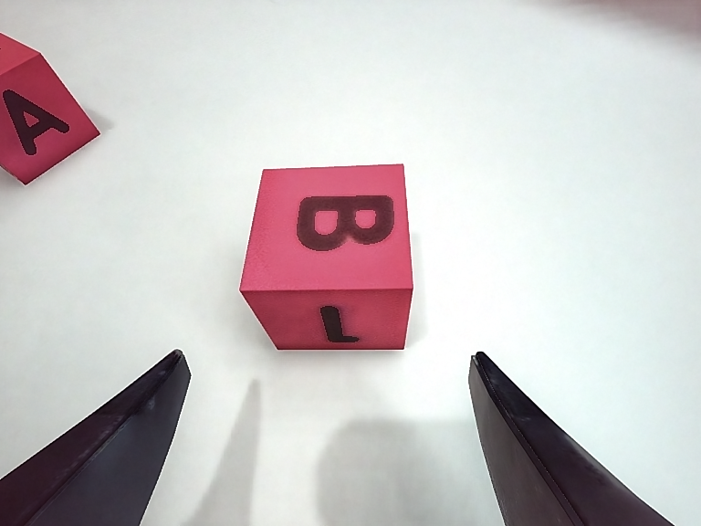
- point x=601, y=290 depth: 16 cm
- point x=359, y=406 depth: 14 cm
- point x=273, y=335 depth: 14 cm
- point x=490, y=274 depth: 17 cm
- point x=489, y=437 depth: 9 cm
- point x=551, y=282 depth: 16 cm
